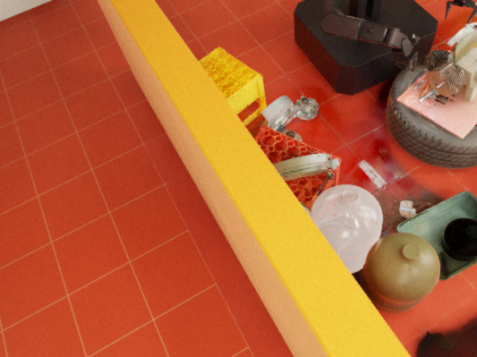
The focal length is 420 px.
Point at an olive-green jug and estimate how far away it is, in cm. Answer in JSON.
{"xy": [399, 275], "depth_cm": 143.5}
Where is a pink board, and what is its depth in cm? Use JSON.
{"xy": [456, 109], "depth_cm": 192.1}
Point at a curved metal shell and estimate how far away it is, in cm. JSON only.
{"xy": [321, 165], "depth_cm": 168.7}
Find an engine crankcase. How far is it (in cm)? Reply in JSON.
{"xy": [470, 66], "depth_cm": 177.7}
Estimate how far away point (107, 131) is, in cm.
236.8
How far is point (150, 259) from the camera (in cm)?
193.6
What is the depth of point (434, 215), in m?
1.870
